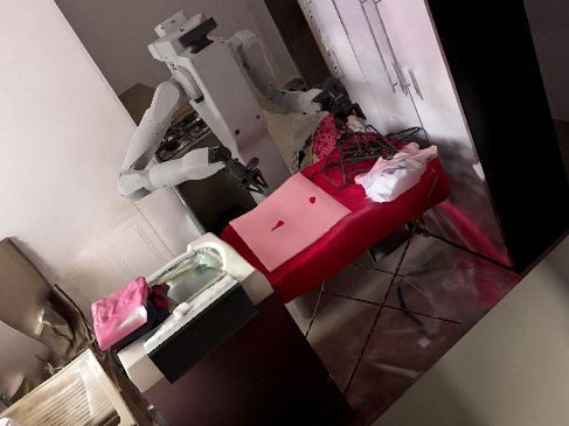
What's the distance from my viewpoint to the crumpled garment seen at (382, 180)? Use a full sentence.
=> The photo places the crumpled garment seen at (382, 180) at a depth of 2.36 m.
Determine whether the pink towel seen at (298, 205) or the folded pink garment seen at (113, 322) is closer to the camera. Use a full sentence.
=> In the depth comparison of the pink towel seen at (298, 205) and the folded pink garment seen at (113, 322), the closer one is the folded pink garment.
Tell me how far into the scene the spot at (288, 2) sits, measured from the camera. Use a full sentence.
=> Measured from the camera, the spot at (288, 2) is 3.94 m away.
